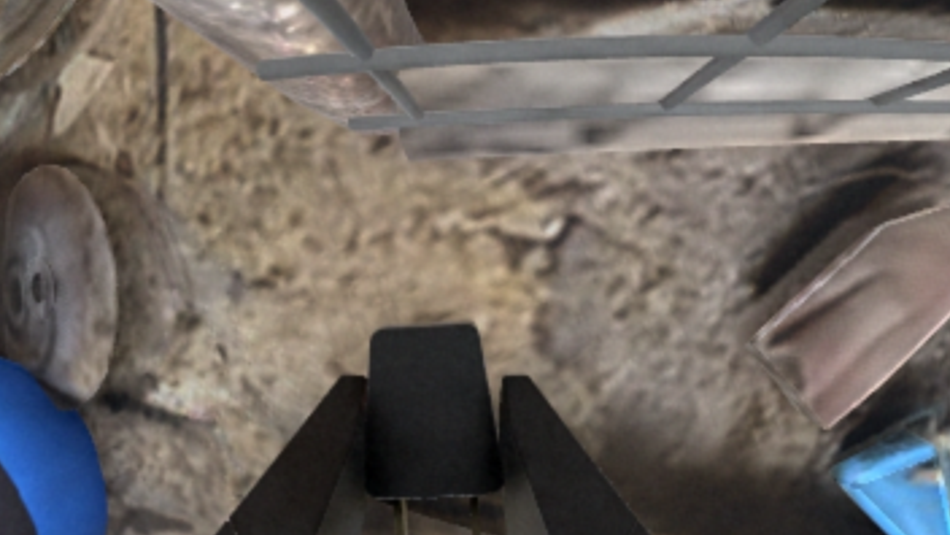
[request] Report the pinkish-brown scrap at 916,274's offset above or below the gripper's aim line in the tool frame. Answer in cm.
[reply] Go 2.3 cm down.
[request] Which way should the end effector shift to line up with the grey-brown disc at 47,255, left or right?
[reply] left
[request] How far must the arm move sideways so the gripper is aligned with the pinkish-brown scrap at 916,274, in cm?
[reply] Estimate: 15.3 cm right.
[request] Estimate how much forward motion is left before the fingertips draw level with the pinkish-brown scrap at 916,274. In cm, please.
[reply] I'd say 5.8 cm.
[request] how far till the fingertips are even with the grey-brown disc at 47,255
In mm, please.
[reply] 83 mm or so.
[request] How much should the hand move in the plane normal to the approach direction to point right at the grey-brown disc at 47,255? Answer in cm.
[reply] Move 13.1 cm left and 3.1 cm down.
